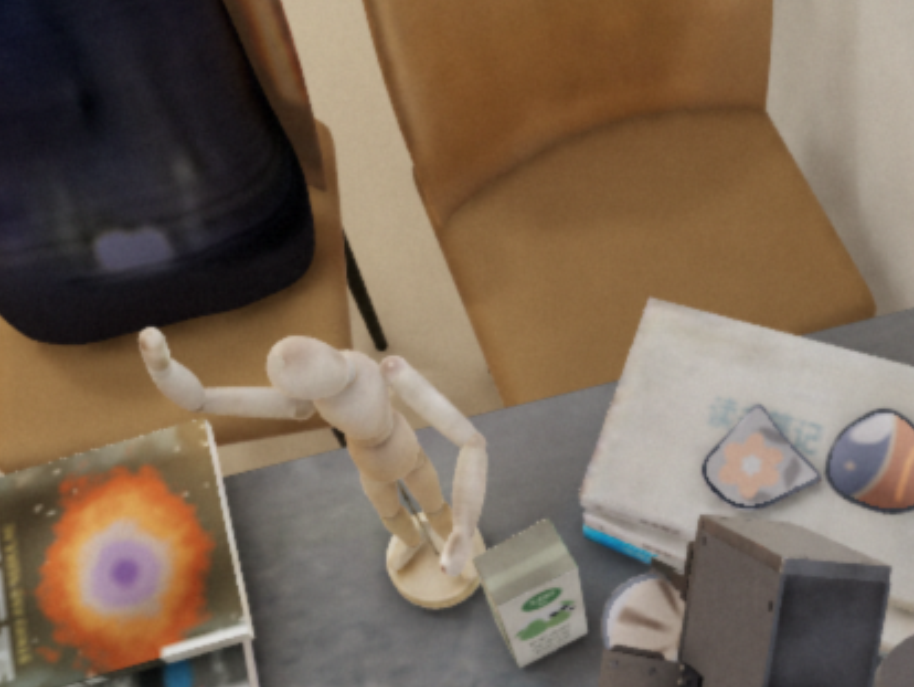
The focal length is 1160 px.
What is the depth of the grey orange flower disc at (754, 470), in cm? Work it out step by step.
True size ≈ 5.9 cm
Opposite edges: (720, 500), (789, 441)
Apparent size = √((789 − 720)² + (500 − 441)²) = 91 px
Distance from the camera = focal length × true size / apparent size = 1160 × 5.9 / 91 = 75.2 cm
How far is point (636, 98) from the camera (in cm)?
127.9
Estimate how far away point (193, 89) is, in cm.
109.1
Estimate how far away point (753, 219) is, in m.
1.228
